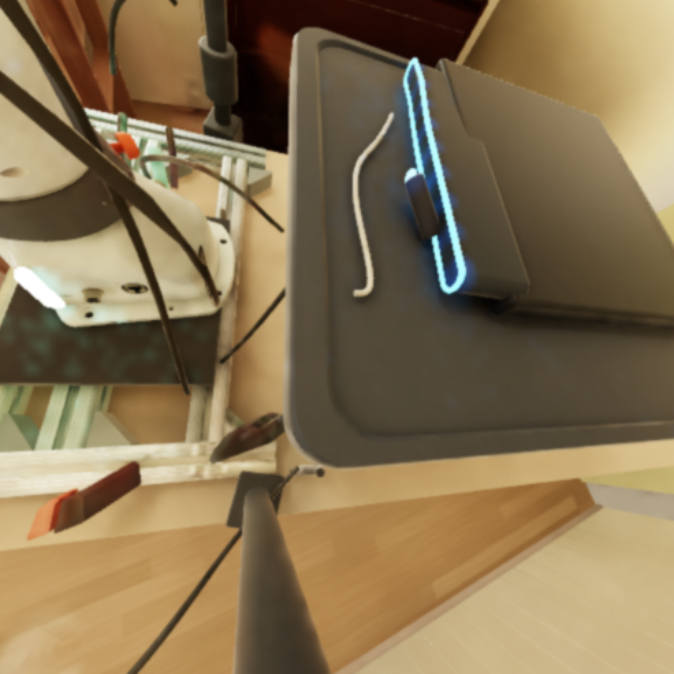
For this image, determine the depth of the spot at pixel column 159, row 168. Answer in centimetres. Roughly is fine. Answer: 32
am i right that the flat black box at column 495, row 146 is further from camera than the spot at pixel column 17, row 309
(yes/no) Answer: no
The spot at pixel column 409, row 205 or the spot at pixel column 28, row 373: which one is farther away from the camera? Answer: spot at pixel column 28, row 373
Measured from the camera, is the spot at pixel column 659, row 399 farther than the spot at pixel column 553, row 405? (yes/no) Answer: yes
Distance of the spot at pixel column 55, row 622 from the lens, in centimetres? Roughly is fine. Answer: 77
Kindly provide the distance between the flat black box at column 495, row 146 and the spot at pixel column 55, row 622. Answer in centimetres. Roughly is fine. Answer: 144
